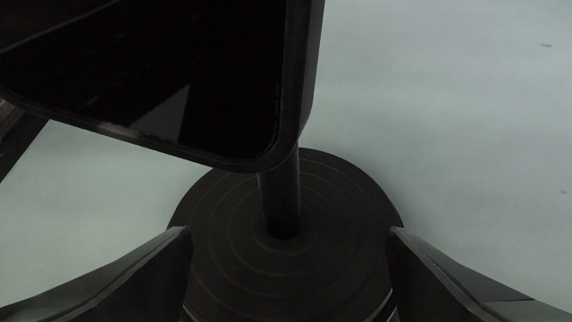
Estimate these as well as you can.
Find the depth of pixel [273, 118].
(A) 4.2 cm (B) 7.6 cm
(B) 7.6 cm
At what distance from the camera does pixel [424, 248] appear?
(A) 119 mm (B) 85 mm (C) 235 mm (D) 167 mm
(A) 119 mm
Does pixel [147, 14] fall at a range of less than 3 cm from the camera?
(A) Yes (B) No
(B) No
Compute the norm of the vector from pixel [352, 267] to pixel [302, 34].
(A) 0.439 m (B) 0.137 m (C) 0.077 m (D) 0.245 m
(B) 0.137 m
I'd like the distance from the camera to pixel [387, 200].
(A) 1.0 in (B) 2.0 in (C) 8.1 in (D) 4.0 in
(C) 8.1 in
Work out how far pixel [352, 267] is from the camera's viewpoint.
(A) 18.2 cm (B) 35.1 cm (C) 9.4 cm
(A) 18.2 cm
